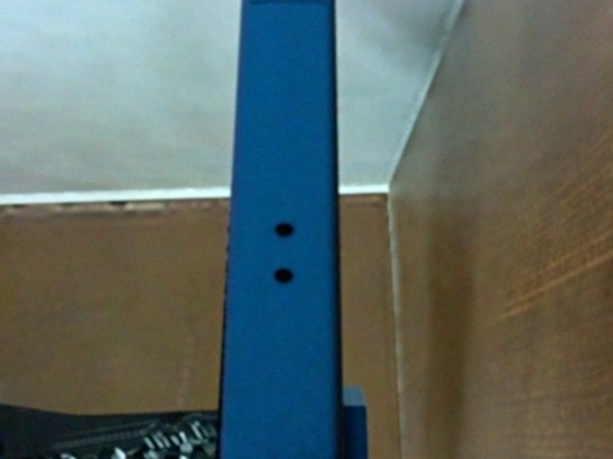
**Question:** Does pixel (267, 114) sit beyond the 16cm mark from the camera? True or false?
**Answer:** false

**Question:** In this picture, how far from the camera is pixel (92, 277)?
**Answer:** approximately 90.5cm

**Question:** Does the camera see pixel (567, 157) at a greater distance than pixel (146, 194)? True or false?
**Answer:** false

